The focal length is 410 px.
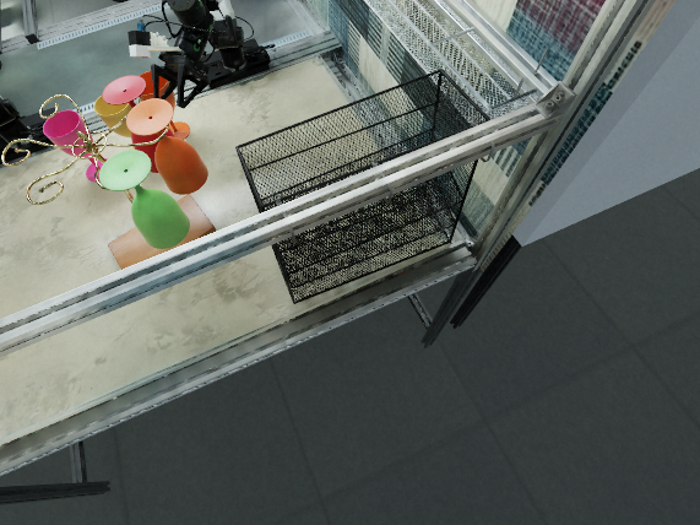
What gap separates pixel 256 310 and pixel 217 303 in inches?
3.36

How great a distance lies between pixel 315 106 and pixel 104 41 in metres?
0.776

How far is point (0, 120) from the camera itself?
0.885 m

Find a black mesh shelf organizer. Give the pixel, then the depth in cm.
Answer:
[294, 301], 73.2 cm

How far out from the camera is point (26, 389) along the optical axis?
74.9cm

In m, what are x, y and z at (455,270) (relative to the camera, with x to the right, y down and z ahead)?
(0.217, 0.013, 0.900)

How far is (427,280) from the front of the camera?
2.918ft

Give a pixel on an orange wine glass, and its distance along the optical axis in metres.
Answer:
(178, 168), 0.677 metres

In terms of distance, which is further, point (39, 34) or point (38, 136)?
point (39, 34)

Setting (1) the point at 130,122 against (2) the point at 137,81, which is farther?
(2) the point at 137,81

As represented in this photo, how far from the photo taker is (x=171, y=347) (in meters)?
0.787

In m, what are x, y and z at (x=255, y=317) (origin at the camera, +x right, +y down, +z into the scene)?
(-0.193, 0.107, 0.815)

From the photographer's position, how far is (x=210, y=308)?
0.823 metres

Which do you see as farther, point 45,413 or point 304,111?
point 304,111

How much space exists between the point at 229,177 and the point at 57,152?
19.65 inches

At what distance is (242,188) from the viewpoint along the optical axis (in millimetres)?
951

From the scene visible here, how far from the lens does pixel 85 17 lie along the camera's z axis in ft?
4.165

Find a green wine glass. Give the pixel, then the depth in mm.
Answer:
[163, 226], 638 mm

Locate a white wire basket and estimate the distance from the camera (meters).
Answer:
(384,16), 0.685 meters

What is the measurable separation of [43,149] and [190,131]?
1.351 feet

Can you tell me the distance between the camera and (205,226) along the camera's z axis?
0.881 meters
